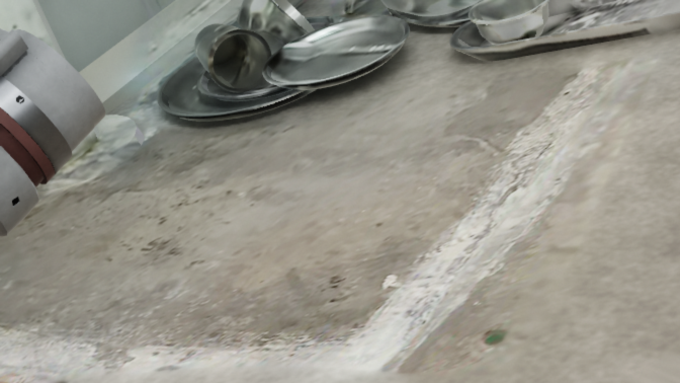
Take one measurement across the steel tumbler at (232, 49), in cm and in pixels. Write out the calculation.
Actual span ≈ 6.8 cm
Edge pixels: (223, 88), (238, 28)
Span in the image = √((238 - 223)² + (88 - 28)²) = 62 px
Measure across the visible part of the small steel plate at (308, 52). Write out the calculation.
Actual span ≈ 16.3 cm
Edge pixels: (264, 78), (409, 29)
Span in the image = √((409 - 264)² + (78 - 29)²) = 153 px
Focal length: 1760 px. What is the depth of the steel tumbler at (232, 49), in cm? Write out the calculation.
Distance = focal length × actual span / span in the image = 1760 × 6.8 / 62 = 193.0 cm
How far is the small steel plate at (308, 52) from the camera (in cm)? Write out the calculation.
Distance = focal length × actual span / span in the image = 1760 × 16.3 / 153 = 187.5 cm
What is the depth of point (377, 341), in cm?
136.6
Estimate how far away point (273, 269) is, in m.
1.527
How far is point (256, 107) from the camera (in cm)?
184.4
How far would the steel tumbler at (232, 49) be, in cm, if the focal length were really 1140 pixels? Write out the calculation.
Distance = focal length × actual span / span in the image = 1140 × 6.8 / 62 = 125.0 cm
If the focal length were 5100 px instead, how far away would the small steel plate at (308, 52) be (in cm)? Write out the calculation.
Distance = focal length × actual span / span in the image = 5100 × 16.3 / 153 = 543.3 cm
